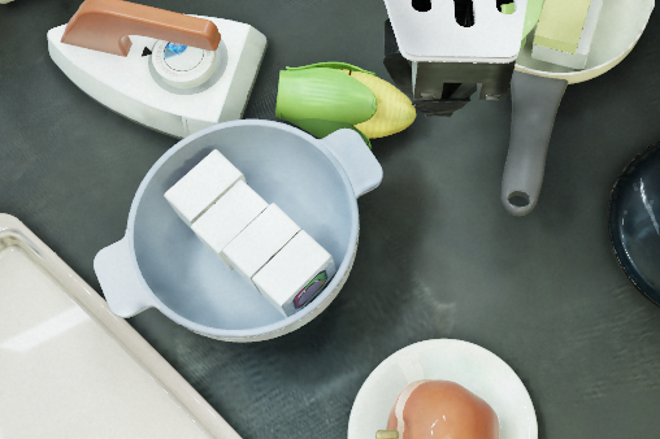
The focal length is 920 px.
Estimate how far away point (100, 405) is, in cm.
49.7
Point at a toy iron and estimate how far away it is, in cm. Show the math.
Position in the image: (163, 72)
Endpoints: (49, 50), (251, 88)
Apparent span = sqrt((251 - 49)^2 + (88 - 50)^2) = 206 px
True span: about 12.1 cm
Distance = focal length * true span / apparent span = 920 * 12.1 / 206 = 54.0 cm
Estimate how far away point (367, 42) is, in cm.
57.5
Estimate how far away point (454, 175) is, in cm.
54.7
